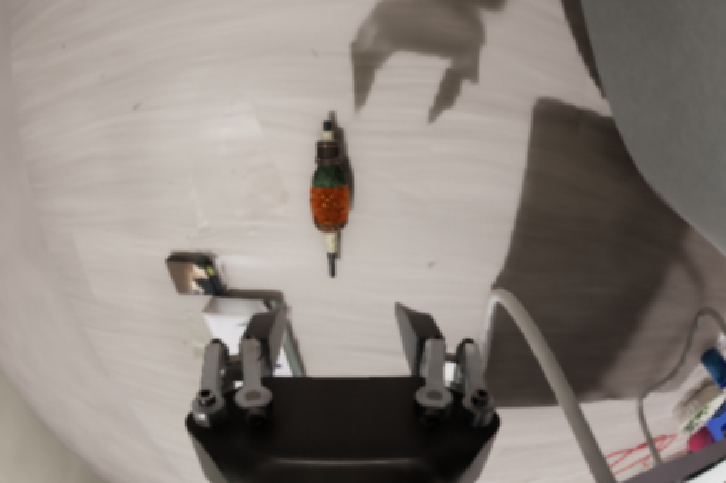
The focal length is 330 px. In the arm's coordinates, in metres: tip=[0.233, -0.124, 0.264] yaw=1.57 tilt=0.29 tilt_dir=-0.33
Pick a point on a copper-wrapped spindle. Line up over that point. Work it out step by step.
Copper-wrapped spindle: at (334, 201)
Where the gripper would land: (356, 206)
Gap right in the picture ≈ -0.020 m
Gap up in the picture ≈ 0.018 m
Picture right, in the arm's axes = (cos(yaw), sin(yaw)) = (cos(1.57), sin(1.57)) = (0.001, 1.000)
Picture up, in the arm's axes = (-sin(yaw), cos(yaw)) = (-1.000, 0.001)
Move = gap right × picture right + gap up × picture up = -0.020 × (0.001, 1.000) + 0.018 × (-1.000, 0.001) = (-0.018, -0.020) m
Target = tip + move = (0.233, -0.124) + (-0.018, -0.020) = (0.215, -0.144) m
Length of the move = √((-0.018)² + (-0.020)²) = 0.027 m
Lined up before the move (within 0.02 m)? 0.027 ≥ 0.02, so no
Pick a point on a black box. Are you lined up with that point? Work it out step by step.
Black box: at (198, 278)
Where the gripper would land: (356, 206)
Gap right in the picture ≈ -0.198 m
Gap up in the picture ≈ -0.093 m
Picture right, in the arm's axes = (cos(yaw), sin(yaw)) = (cos(1.57), sin(1.57)) = (0.001, 1.000)
Picture up, in the arm's axes = (-sin(yaw), cos(yaw)) = (-1.000, 0.001)
Move = gap right × picture right + gap up × picture up = -0.198 × (0.001, 1.000) + (-0.093) × (-1.000, 0.001) = (0.093, -0.198) m
Target = tip + move = (0.233, -0.124) + (0.093, -0.198) = (0.326, -0.322) m
Length of the move = √(0.093² + (-0.198)²) = 0.219 m
Lined up (within 0.02 m)? 0.219 ≥ 0.02, so no
